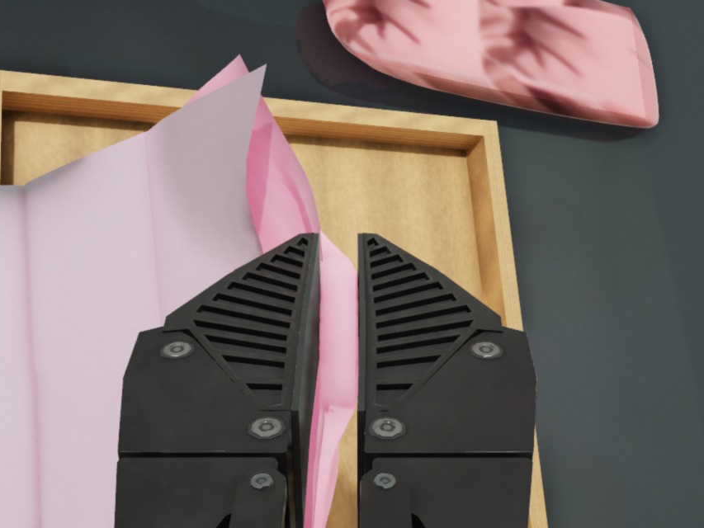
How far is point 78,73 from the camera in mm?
349

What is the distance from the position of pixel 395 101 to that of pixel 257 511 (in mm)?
319

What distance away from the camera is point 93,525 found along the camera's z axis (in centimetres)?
24.4

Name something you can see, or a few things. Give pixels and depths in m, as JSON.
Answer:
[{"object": "wooden tray", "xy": [300, 113], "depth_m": 0.355}]

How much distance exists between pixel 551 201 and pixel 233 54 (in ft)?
0.565

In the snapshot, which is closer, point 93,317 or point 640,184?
point 93,317

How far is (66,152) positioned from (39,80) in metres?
0.029

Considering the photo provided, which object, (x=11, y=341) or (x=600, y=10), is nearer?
(x=11, y=341)

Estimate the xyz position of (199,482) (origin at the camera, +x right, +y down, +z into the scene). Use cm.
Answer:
(-2.1, 2.9, 11.4)

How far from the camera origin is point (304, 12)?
1.306 feet

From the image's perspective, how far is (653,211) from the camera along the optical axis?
451 millimetres

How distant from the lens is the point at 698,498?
1.363ft

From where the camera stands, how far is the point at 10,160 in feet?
1.056

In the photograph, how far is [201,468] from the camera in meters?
0.117

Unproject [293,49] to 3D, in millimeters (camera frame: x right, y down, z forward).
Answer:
(-27, -99, 391)

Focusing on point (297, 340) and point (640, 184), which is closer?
point (297, 340)

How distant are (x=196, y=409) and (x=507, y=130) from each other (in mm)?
327

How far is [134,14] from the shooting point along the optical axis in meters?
0.365
